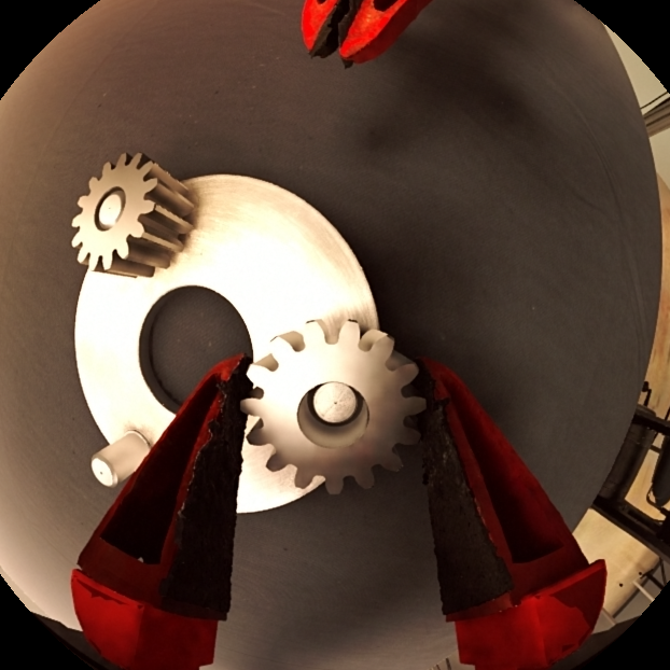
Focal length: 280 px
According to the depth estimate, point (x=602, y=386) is 10.3 centimeters from the camera.
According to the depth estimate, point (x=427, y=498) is 10.6 centimeters from the camera.
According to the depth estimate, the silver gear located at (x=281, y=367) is 5.9 centimeters from the camera.
